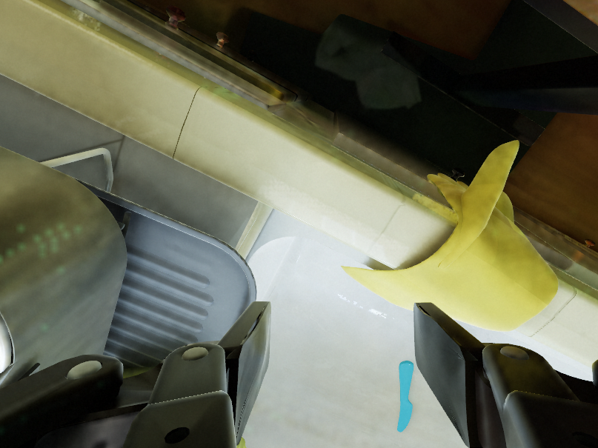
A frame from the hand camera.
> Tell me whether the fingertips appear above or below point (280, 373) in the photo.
In the photo, the fingertips are above point (280, 373).
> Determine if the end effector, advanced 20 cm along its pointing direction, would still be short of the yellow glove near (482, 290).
Nope.
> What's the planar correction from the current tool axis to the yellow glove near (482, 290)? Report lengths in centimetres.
Aligning the claw with the yellow glove near (482, 290) in gripper coordinates takes 10.6 cm to the right and 1.2 cm down.
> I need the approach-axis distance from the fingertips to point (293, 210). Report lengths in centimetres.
Point (293, 210) lies ahead of the gripper tips, along the gripper axis, by 9.4 cm.
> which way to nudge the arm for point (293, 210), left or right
Measured against the claw, point (293, 210) lies left.
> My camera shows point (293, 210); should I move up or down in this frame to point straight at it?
Judging by the wrist camera, the tool tip reaches alignment with point (293, 210) by moving up.
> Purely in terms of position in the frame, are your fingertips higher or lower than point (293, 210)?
In the frame, the fingertips appear lower than point (293, 210).
